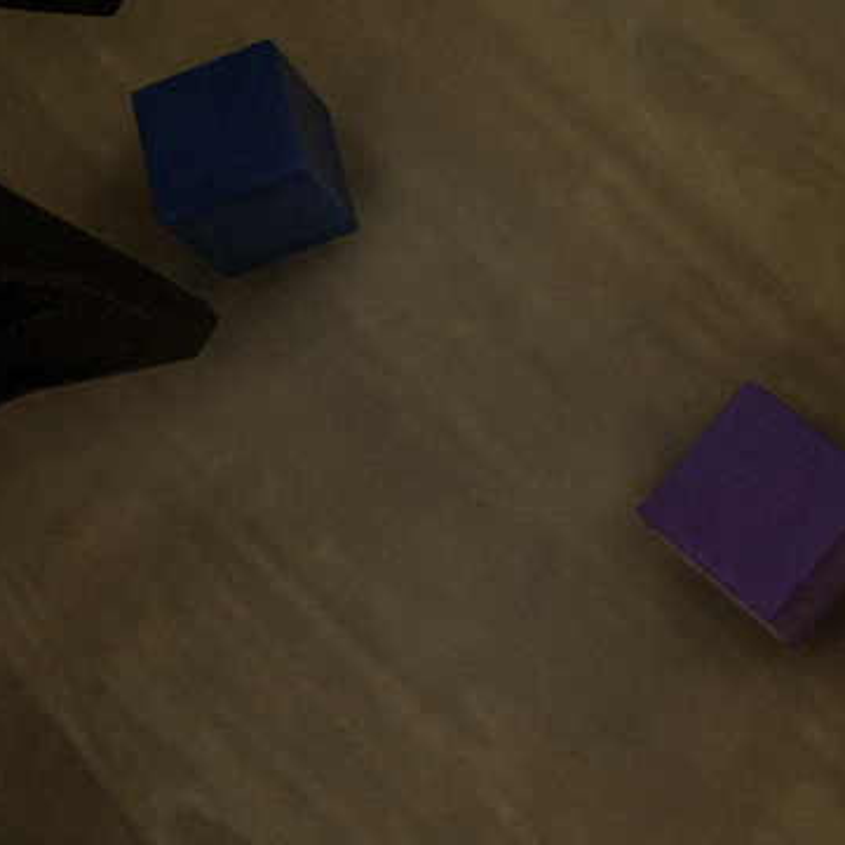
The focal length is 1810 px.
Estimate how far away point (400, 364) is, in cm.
30.0
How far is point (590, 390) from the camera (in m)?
0.291
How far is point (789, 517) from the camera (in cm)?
25.1
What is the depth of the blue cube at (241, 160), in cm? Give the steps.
Physical span ≈ 3.5 cm
Endpoints: (205, 63), (278, 260)
Apparent span = sqrt((278 - 205)^2 + (260 - 63)^2) = 210 px
Distance = focal length * physical span / apparent span = 1810 * 3.5 / 210 = 30.2 cm
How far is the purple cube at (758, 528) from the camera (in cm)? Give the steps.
Physical span ≈ 2.6 cm
Endpoints: (712, 584), (831, 441)
Apparent span = sqrt((831 - 712)^2 + (584 - 441)^2) = 186 px
Distance = focal length * physical span / apparent span = 1810 * 2.6 / 186 = 25.3 cm
